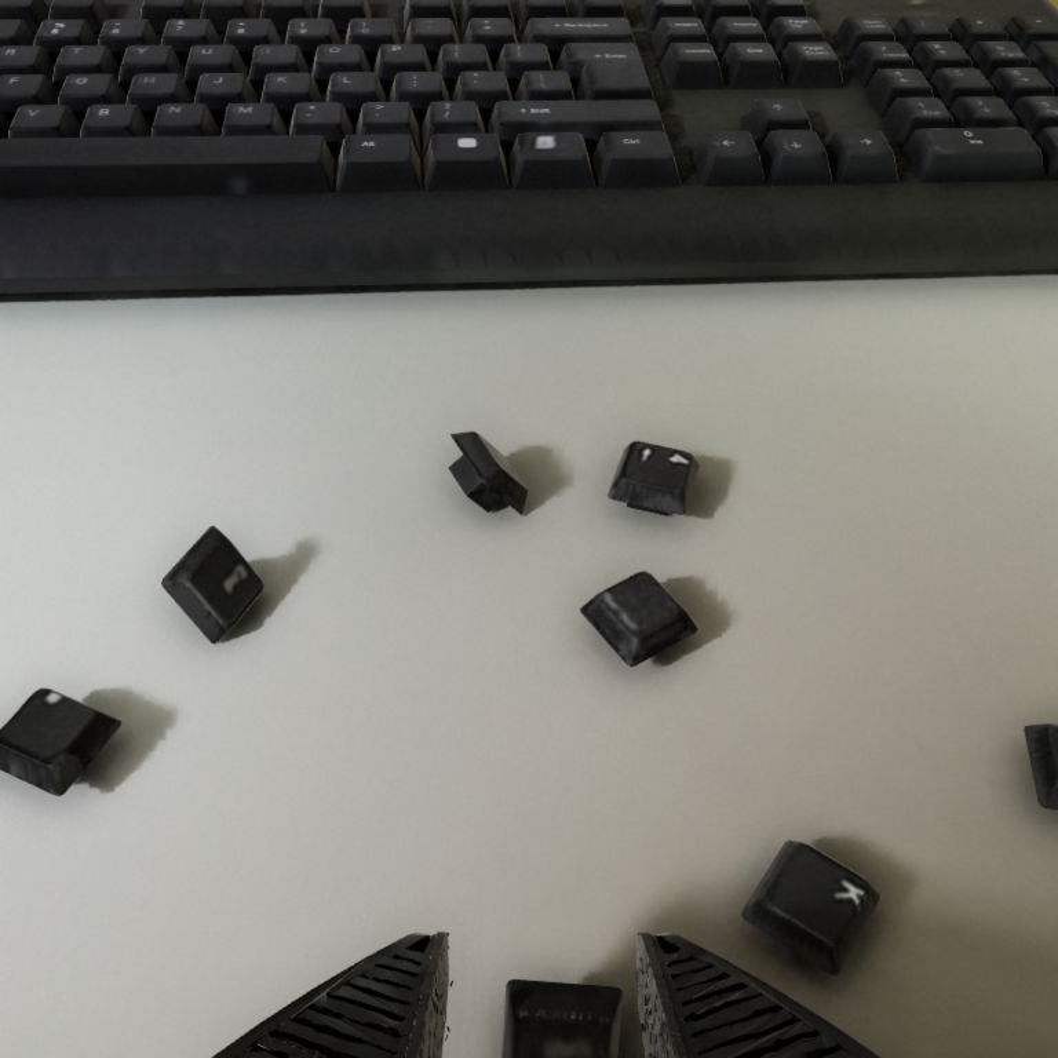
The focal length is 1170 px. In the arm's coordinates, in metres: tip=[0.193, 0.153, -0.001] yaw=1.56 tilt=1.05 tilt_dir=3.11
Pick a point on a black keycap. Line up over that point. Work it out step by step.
Black keycap: pixel (212, 586)
Spot straight below the gripper: (539, 992)
Error right in the picture ≈ -0.065 m
Error up in the picture ≈ 0.082 m
Picture right, in the arm's axes = (cos(yaw), sin(yaw)) = (cos(1.56), sin(1.56)) = (0.011, 1.000)
Picture up, in the arm's axes = (-sin(yaw), cos(yaw)) = (-1.000, 0.011)
Move = error right × picture right + error up × picture up = -0.065 × (0.011, 1.000) + 0.082 × (-1.000, 0.011) = (-0.083, -0.064) m
Goal = tip + move = (0.193, 0.153) + (-0.083, -0.064) = (0.110, 0.089) m
Length of the move = √((-0.083)² + (-0.064)²) = 0.105 m
Lined up before moving (within 0.02 m)? 0.105 ≥ 0.02, so no
